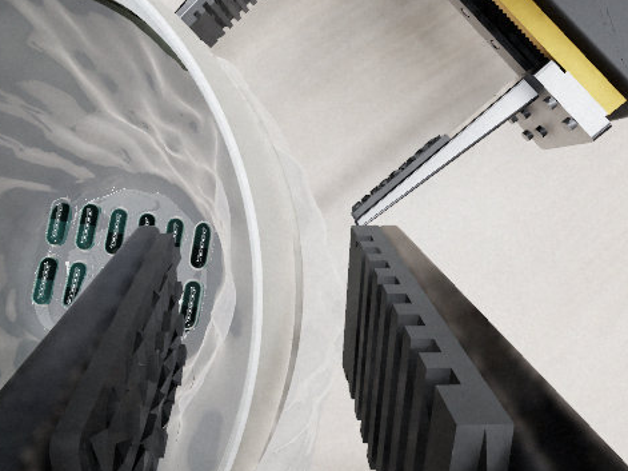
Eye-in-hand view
- I want to know how far the surface at <407, 184> is from the camera. Use mm. Number only.
= 146
- I want to know how far the surface at <376, 178> is from the camera. Use mm. Number only.
= 233
- I want to know how far the surface at <164, 419> is from the camera. Use mm. Number only.
= 58
- I want to know how far the surface at <559, 355> is from the camera. Use mm. Number only.
= 239
